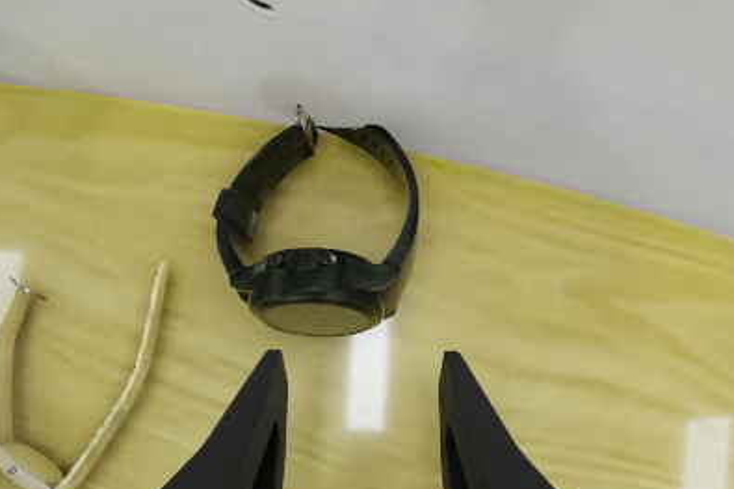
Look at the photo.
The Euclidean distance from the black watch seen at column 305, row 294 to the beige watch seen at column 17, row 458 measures fourteen centimetres.
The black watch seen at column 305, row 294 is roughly eight centimetres across.
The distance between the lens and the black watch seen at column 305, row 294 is sixteen centimetres.
